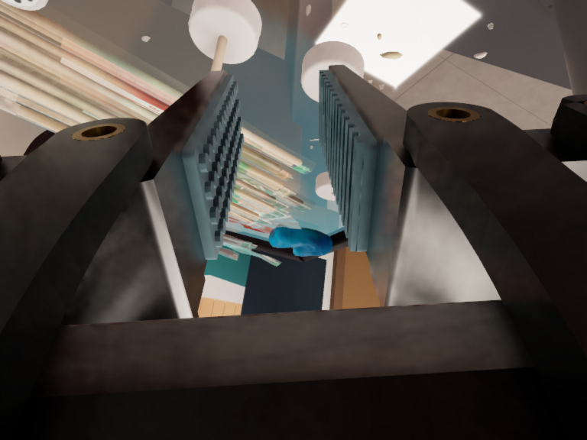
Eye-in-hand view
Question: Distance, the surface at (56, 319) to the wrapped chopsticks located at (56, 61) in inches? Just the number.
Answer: 8.2

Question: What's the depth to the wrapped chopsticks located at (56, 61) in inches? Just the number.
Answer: 7.0

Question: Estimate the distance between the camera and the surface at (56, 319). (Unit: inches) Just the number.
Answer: 0.9

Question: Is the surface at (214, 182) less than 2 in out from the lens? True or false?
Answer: false

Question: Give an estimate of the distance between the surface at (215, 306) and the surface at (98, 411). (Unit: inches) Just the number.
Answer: 16.9

